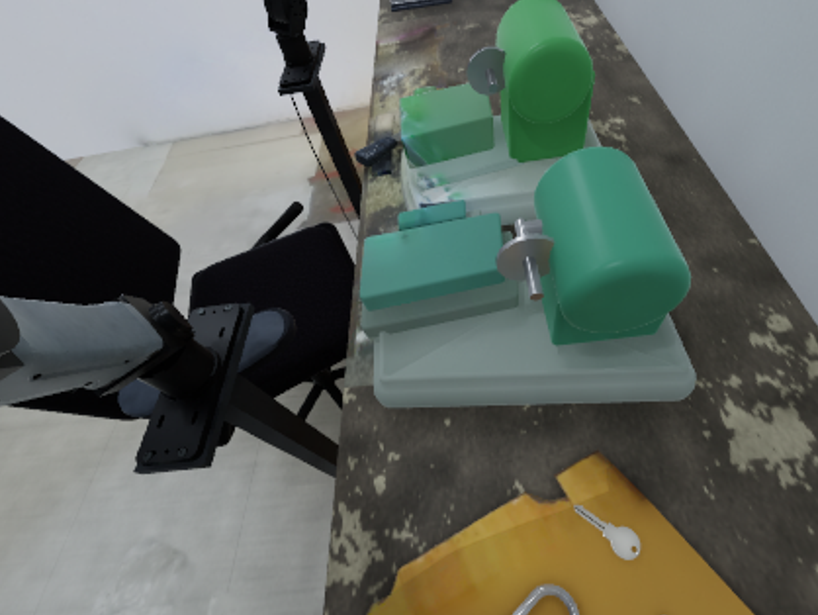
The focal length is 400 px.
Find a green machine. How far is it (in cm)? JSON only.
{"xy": [617, 343], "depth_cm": 41.7}
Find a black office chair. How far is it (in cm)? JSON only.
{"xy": [294, 377], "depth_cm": 95.0}
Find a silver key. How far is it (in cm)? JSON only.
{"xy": [627, 537], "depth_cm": 34.6}
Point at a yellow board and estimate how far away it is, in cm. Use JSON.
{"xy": [548, 545], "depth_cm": 35.1}
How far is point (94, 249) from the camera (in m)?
0.855
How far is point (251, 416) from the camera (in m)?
0.545
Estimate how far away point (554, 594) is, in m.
0.321
